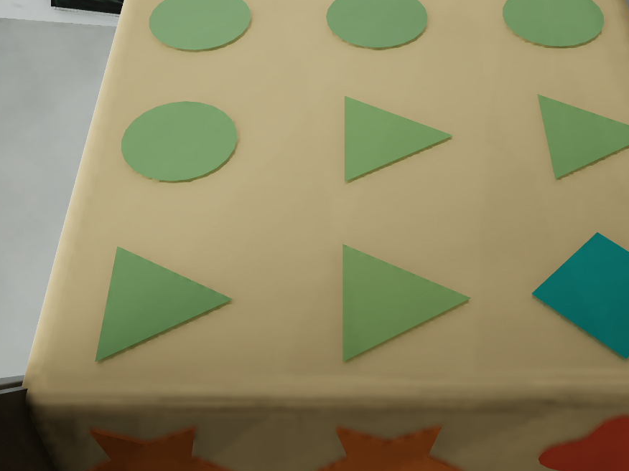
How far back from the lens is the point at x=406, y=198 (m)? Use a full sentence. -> The distance from the camera to the point at x=406, y=198 is 0.09 metres.
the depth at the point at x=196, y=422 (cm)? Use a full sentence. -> Relative to the camera, the point at x=196, y=422 sits at a depth of 8 centimetres.
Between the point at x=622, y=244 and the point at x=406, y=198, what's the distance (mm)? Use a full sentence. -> The segment joining the point at x=622, y=244 and the point at x=406, y=198 has a length of 19 millimetres.
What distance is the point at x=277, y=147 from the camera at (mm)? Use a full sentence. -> Looking through the camera, the point at x=277, y=147 is about 94 millimetres away.
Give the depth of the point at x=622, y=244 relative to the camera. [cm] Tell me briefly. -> The depth of the point at x=622, y=244 is 8 centimetres.
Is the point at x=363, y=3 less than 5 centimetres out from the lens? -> Nope
